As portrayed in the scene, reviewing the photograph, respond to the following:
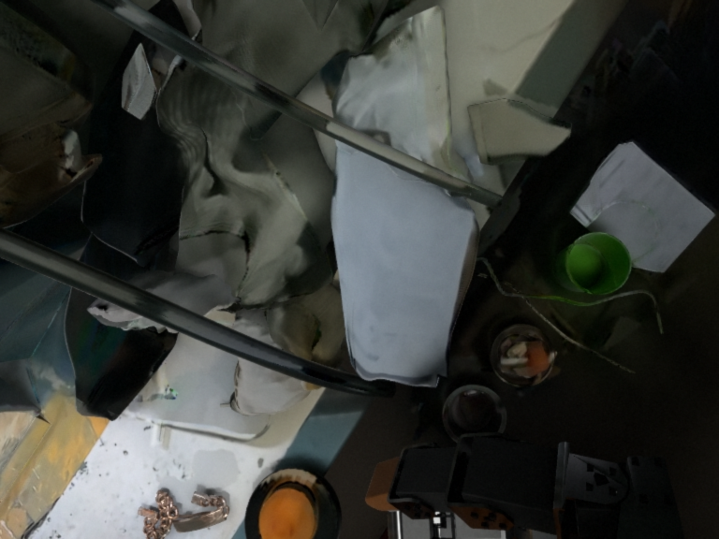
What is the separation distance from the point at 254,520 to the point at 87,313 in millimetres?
204

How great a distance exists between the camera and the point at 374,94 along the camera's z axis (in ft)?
1.25

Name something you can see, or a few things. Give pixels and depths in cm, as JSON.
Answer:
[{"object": "green cup", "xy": [595, 265], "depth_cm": 76.6}, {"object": "chain bracelet", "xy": [196, 522], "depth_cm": 39.9}]

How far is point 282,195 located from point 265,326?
3.76 inches

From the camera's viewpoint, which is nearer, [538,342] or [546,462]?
[546,462]

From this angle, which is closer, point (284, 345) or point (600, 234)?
point (284, 345)

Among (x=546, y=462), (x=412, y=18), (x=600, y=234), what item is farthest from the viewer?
(x=600, y=234)

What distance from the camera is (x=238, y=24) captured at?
358 mm

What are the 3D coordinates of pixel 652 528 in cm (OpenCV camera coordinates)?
(12.3, 10.8, 21.0)

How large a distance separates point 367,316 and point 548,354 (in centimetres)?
46.8

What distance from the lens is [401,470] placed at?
306mm

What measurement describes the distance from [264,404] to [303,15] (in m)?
0.29

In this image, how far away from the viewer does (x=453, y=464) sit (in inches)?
10.80

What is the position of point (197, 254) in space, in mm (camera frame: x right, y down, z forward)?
(-116, -11, 361)

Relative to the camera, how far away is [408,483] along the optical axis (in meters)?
0.29

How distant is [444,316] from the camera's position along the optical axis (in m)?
0.38

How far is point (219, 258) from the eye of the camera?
359 millimetres

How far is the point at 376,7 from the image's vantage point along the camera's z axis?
36.4 cm
